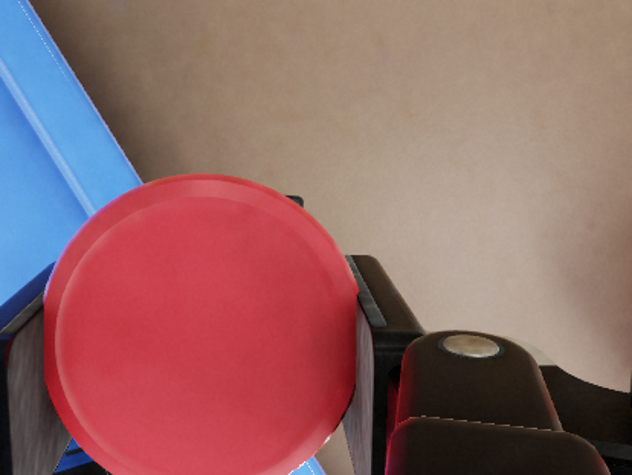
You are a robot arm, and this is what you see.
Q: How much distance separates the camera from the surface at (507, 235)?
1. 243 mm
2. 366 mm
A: 1
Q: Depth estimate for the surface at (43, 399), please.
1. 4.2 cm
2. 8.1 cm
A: 2
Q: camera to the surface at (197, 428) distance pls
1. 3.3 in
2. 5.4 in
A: 1
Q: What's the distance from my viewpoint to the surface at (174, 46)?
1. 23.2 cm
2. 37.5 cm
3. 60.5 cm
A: 1
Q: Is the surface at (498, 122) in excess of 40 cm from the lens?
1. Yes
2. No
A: 2
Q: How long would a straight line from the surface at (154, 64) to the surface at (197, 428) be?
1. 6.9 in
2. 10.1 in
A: 1
